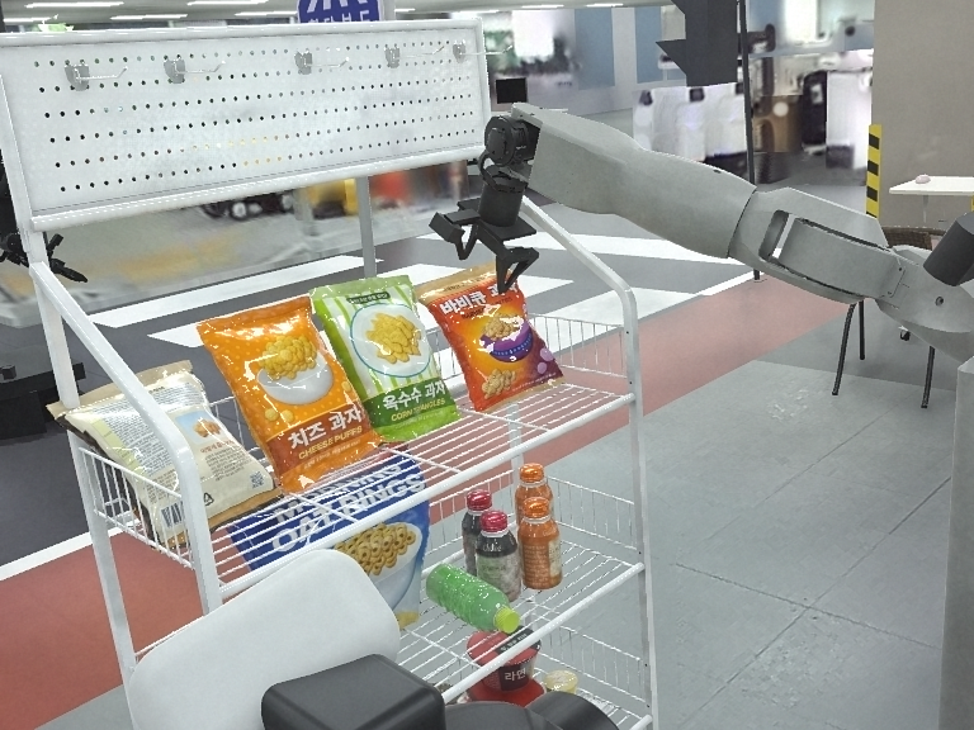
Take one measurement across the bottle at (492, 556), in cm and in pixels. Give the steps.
True span ~ 6.0 cm
Opposite edges: (475, 558), (518, 554)
Span in the image = sqrt((518 - 475)**2 + (558 - 554)**2) = 43 px
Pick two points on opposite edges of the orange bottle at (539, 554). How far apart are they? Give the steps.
True span ~ 13.7 cm
Opposite edges: (535, 496), (542, 590)
Span in the image = sqrt((542 - 535)**2 + (590 - 496)**2) = 94 px
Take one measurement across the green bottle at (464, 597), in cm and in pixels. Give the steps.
True span ~ 5.8 cm
Opposite edges: (455, 615), (476, 577)
Span in the image = sqrt((476 - 455)**2 + (615 - 577)**2) = 43 px
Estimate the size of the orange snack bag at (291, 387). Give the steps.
True span ~ 22.7 cm
Opposite edges: (249, 309), (335, 468)
Span in the image = sqrt((335 - 249)**2 + (468 - 309)**2) = 181 px
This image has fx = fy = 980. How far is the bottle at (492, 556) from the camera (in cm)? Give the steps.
Distance = focal length * true span / span in the image = 980 * 6.0 / 43 = 136.7 cm
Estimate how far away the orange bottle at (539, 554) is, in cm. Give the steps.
Distance = focal length * true span / span in the image = 980 * 13.7 / 94 = 142.8 cm
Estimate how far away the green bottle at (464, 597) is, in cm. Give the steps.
Distance = focal length * true span / span in the image = 980 * 5.8 / 43 = 132.2 cm
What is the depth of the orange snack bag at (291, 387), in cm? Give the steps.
Distance = focal length * true span / span in the image = 980 * 22.7 / 181 = 122.9 cm
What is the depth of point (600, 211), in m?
1.249
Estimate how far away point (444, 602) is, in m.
1.357
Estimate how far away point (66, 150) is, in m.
1.032
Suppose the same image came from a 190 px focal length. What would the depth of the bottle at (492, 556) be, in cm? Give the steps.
Distance = focal length * true span / span in the image = 190 * 6.0 / 43 = 26.5 cm
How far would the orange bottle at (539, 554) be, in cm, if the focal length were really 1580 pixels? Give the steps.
Distance = focal length * true span / span in the image = 1580 * 13.7 / 94 = 230.3 cm
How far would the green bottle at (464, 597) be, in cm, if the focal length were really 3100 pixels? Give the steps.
Distance = focal length * true span / span in the image = 3100 * 5.8 / 43 = 418.1 cm
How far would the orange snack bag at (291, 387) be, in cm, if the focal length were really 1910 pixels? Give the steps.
Distance = focal length * true span / span in the image = 1910 * 22.7 / 181 = 239.5 cm
